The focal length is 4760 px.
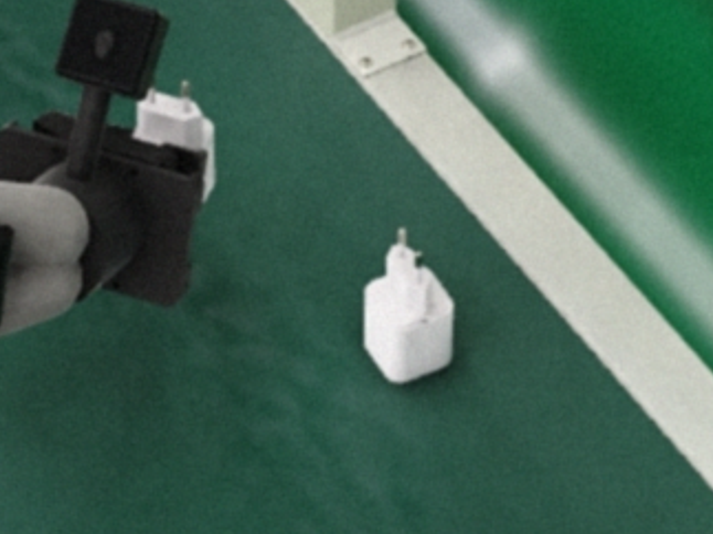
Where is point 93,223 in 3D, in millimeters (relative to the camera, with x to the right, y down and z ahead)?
(-120, -20, 2170)

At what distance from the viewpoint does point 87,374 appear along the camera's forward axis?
7.603 ft

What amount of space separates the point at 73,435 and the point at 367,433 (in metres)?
0.14

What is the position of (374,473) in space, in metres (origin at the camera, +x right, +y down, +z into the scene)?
(0.008, 0.099, 2.276)

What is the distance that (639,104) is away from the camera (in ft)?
8.07

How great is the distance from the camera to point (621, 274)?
7.762 feet

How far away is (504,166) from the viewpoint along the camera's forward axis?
7.929 ft

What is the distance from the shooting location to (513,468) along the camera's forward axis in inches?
89.71

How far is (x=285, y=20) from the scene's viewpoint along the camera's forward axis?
2.49 metres

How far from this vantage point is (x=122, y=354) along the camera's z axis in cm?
232.7

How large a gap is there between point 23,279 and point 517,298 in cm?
30.4

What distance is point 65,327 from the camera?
7.671ft

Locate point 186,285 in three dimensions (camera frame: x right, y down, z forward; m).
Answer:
(-0.080, 0.009, 2.227)

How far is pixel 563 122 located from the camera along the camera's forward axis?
2.45m
